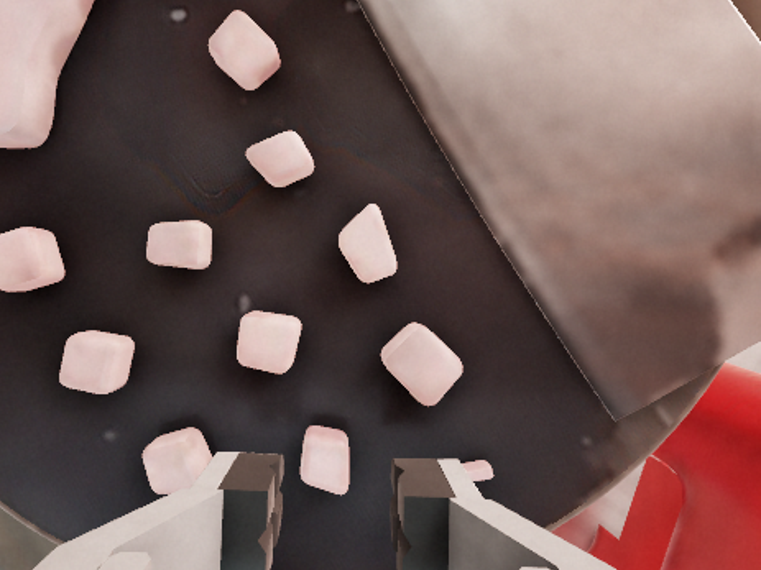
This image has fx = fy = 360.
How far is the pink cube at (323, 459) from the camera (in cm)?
9.8
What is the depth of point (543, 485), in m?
0.11
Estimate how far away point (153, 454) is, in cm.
9.8
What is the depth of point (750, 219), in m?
0.11
